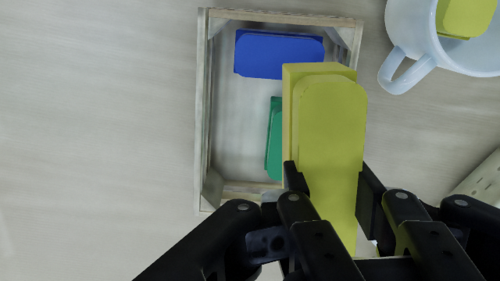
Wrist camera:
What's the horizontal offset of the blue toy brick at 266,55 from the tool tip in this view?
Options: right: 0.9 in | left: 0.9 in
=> left: 0.9 in
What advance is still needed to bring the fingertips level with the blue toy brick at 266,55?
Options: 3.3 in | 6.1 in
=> 3.3 in
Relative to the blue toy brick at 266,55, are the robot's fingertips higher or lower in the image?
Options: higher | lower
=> lower
